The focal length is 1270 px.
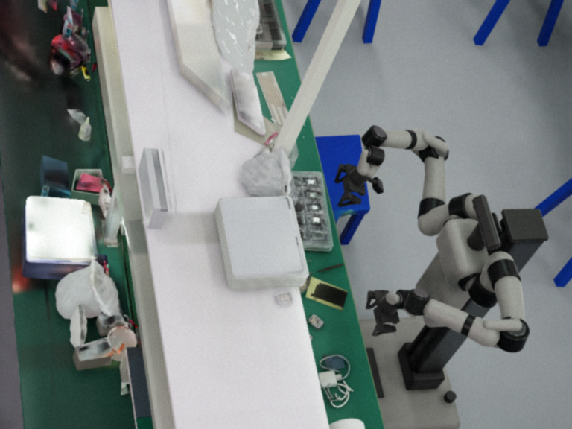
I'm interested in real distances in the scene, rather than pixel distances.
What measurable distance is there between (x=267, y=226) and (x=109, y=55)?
0.806 meters

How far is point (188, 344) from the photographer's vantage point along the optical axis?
342.8 centimetres

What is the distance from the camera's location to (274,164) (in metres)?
3.715

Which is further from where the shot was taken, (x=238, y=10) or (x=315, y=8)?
(x=315, y=8)

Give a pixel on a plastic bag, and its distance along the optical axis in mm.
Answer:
[268, 167], 3711 mm

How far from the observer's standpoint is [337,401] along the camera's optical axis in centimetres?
392.2

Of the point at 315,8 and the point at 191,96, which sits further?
the point at 315,8

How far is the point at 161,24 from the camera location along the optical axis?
4012 mm

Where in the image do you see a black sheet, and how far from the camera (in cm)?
(339, 297), 412.6 cm

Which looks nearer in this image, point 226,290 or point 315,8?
point 226,290

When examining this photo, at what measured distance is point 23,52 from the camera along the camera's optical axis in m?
4.346

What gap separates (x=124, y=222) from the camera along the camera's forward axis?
367.6 cm

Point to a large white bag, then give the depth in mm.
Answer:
(72, 293), 3761 mm

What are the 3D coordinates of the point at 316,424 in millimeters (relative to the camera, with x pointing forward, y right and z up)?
(3396, 81, -561)

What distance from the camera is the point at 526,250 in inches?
153.86

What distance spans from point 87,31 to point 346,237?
141.0cm

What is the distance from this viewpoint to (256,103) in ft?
12.792

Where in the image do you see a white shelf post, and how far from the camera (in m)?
[302,102], 3.564 m

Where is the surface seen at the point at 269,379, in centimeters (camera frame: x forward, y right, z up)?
(343.3, -4.5, -44.6)

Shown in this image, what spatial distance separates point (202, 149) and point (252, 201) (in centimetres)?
26.9

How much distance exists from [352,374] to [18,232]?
1.137m
